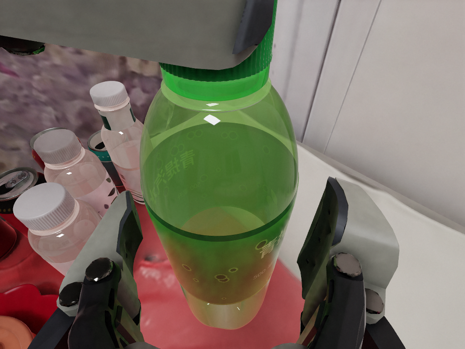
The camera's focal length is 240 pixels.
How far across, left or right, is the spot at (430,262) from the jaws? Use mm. 294 mm right
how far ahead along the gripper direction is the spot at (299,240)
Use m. 0.131 m
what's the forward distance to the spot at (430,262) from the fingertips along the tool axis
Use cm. 9.8 cm
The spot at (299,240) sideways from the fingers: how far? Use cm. 10.9 cm right
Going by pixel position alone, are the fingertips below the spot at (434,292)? No
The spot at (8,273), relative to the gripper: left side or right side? Left
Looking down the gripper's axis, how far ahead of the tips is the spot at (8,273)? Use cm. 7.7 cm
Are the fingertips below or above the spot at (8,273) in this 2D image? Above
